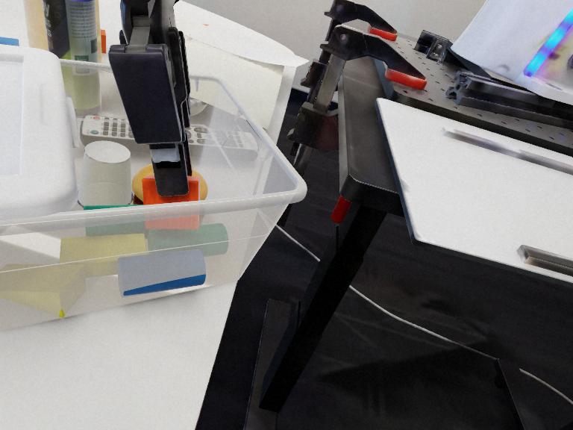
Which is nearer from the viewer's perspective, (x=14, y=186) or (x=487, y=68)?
(x=14, y=186)

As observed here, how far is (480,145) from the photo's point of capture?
310 millimetres

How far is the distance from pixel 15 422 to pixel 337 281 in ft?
1.582

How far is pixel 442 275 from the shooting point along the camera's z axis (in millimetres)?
1654

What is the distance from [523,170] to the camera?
295 mm

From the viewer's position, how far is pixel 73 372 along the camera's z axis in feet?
0.773

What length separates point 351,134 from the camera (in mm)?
271

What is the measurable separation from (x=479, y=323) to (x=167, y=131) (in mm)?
1581

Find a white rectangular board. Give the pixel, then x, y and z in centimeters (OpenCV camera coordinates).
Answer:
(485, 173), at (14.3, -3.0, 26.9)

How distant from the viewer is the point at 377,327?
132.1 centimetres

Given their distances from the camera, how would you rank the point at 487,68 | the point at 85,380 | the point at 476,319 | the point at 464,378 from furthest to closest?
the point at 476,319 > the point at 464,378 > the point at 487,68 > the point at 85,380

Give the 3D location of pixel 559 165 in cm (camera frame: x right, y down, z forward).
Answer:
(23.0, -4.2, 31.4)

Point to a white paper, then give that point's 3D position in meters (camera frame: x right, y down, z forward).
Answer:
(241, 45), at (-0.088, -0.330, 0.731)

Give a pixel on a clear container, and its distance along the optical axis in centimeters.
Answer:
[42,261], 20.6 centimeters

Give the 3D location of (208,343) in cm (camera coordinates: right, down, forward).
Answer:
(-5.8, 9.4, 27.6)

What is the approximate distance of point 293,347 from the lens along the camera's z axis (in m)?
0.748

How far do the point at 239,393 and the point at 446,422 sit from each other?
624mm

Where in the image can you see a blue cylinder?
[153,288]

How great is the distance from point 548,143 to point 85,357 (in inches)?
16.83

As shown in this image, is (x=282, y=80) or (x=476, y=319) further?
(x=476, y=319)

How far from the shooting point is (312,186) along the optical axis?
1935mm
